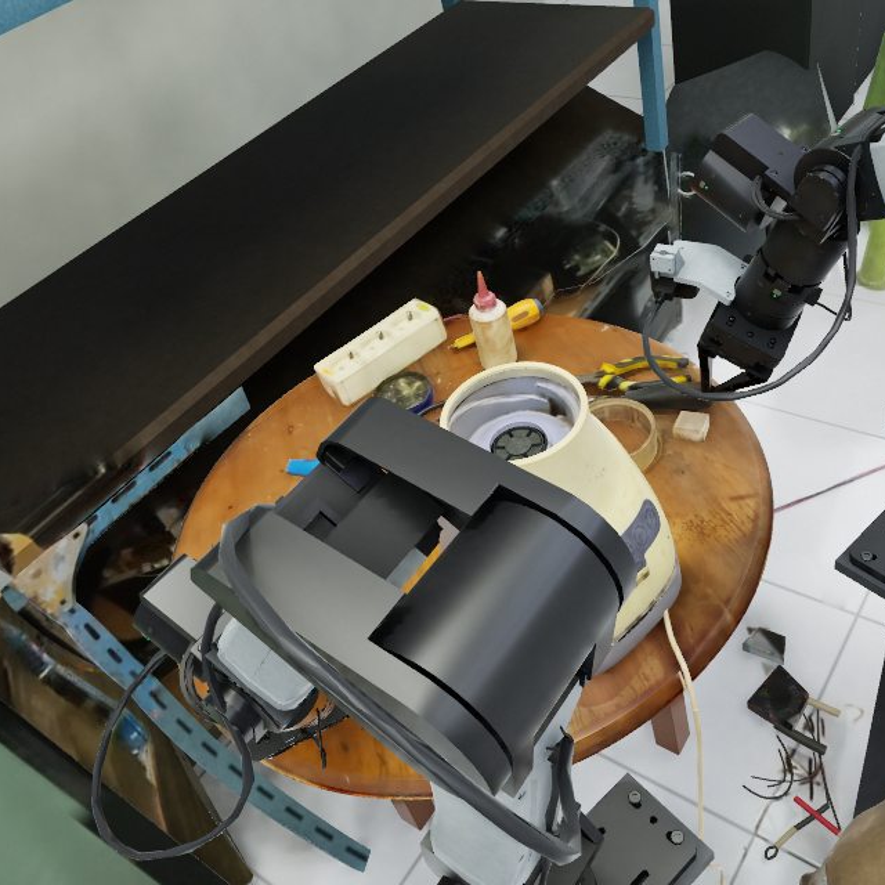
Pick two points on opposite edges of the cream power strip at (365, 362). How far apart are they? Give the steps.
Actual size ≈ 16.4 cm
Edges: (325, 389), (441, 312)
Apparent size = √((441 - 325)² + (389 - 312)²) = 139 px
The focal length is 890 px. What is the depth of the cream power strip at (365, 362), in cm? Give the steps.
Distance from the camera = focal length × actual size / apparent size = 890 × 16.4 / 139 = 105.0 cm
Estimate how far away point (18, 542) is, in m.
0.89
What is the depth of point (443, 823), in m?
0.44
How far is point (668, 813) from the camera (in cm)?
61.8
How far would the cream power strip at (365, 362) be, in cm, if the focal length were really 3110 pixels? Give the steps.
Distance from the camera = focal length × actual size / apparent size = 3110 × 16.4 / 139 = 366.9 cm
